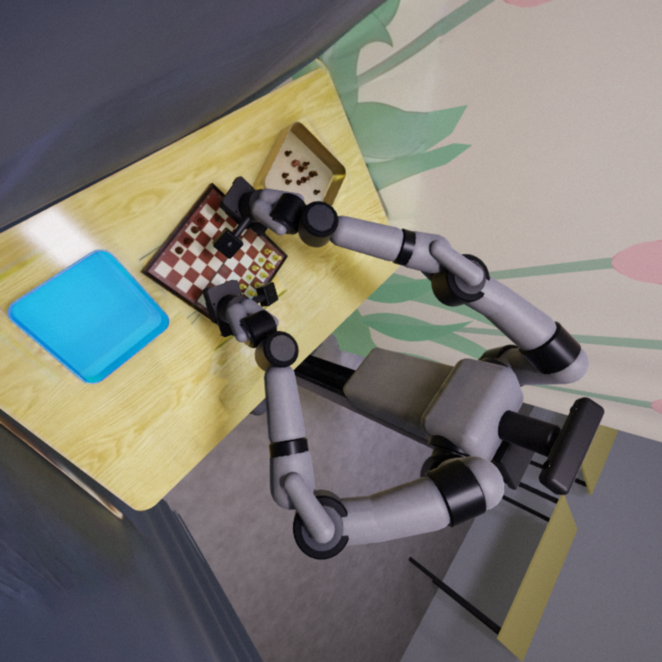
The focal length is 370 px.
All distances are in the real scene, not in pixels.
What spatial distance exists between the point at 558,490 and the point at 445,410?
0.221m

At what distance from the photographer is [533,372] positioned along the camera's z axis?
0.740 metres

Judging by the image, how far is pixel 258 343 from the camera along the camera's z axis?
0.652 metres

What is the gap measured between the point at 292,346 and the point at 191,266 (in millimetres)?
315

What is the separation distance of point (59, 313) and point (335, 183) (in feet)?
2.240

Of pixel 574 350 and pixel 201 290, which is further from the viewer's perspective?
pixel 201 290

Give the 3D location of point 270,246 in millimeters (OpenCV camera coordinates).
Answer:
(-145, -201, 884)

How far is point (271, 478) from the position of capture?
58.4cm

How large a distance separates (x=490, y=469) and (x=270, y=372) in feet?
1.274

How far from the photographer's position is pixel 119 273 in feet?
2.340

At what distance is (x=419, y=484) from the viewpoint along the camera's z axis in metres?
0.593

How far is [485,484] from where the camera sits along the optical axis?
57.6cm

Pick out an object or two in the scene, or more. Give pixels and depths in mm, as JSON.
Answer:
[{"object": "blue plastic box", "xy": [71, 307], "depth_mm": 674}]

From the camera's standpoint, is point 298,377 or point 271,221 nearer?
point 271,221

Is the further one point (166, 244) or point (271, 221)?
point (166, 244)

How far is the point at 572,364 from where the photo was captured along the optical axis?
2.237 ft

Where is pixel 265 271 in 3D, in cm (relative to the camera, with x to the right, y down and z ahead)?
(-15.6, -14.3, 88.6)

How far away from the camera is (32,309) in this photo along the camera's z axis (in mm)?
640
